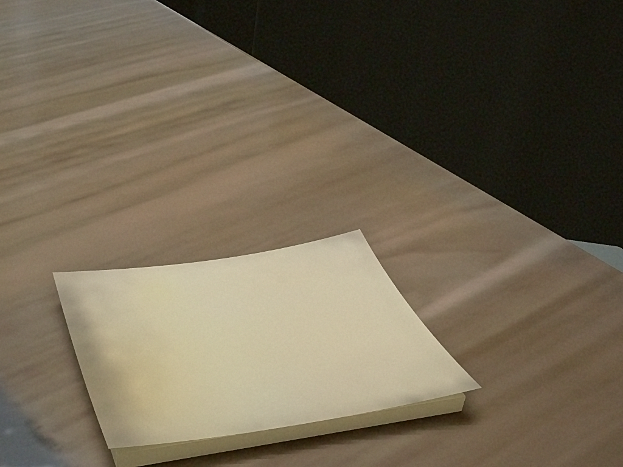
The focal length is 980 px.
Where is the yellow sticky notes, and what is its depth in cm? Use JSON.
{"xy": [274, 382], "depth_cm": 28.0}
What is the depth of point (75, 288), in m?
0.30
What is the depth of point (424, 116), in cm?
192.5
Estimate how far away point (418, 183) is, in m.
0.40
